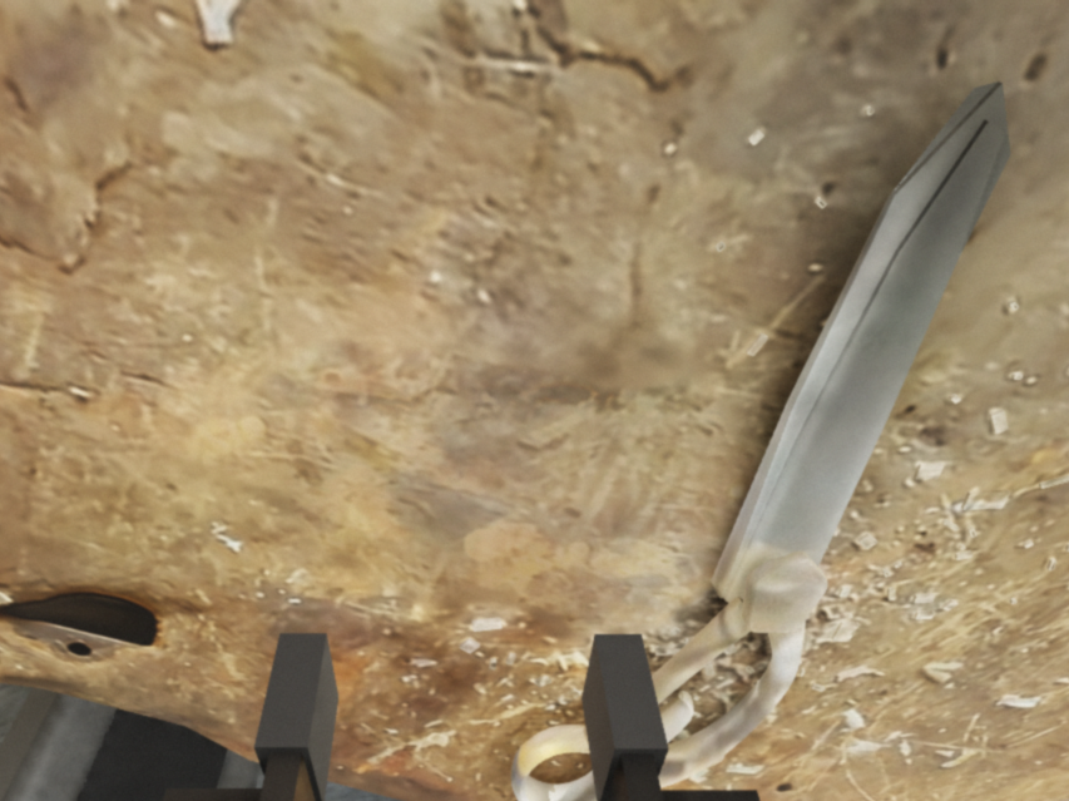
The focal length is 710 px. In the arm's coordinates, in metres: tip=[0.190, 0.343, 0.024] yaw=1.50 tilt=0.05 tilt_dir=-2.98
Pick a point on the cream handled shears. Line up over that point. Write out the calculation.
Cream handled shears: at (772, 548)
Going straight down, the gripper lands at: (462, 370)
Offset right in the image: about 0.086 m
Offset up in the image: about -0.050 m
Image right, in the arm's axes = (cos(yaw), sin(yaw)) = (cos(1.50), sin(1.50)) = (0.071, 0.997)
Image up, in the arm's axes = (-sin(yaw), cos(yaw)) = (-0.997, 0.071)
Move = offset right * image right + offset up * image up = 0.086 * (0.071, 0.997) + (-0.050) * (-0.997, 0.071) = (0.056, 0.082) m
New position = tip + move = (0.190, 0.343) + (0.056, 0.082) = (0.246, 0.425) m
Distance to move = sqrt(0.056^2 + 0.082^2) = 0.099 m
Lined up before the move (within 0.02 m)? 0.099 >= 0.02, so no
